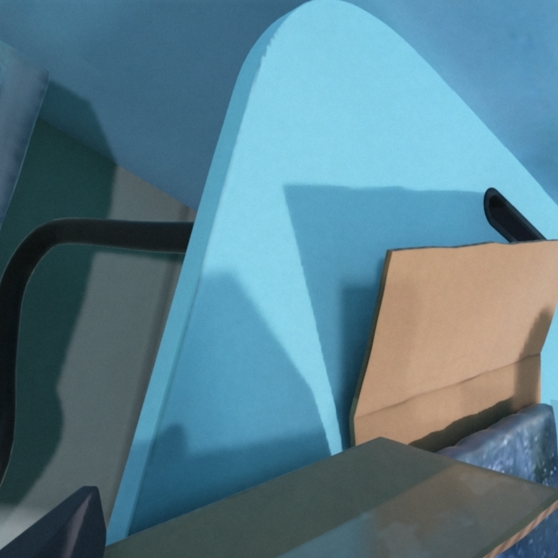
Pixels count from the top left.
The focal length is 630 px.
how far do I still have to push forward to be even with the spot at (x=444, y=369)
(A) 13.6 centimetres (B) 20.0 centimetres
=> (A)
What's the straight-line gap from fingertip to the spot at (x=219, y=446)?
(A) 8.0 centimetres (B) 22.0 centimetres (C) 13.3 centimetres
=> (A)
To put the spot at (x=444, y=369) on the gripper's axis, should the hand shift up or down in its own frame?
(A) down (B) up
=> (A)
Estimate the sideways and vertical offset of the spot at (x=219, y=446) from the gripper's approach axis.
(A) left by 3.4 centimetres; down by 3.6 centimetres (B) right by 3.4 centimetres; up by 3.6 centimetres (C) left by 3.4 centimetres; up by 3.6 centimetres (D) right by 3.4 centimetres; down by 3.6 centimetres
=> (A)
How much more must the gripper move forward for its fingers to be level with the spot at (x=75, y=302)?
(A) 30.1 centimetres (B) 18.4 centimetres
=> (A)
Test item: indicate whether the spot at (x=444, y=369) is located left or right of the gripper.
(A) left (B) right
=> (B)
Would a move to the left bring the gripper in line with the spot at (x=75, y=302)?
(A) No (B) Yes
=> (B)
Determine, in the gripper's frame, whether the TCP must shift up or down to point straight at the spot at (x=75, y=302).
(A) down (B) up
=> (A)
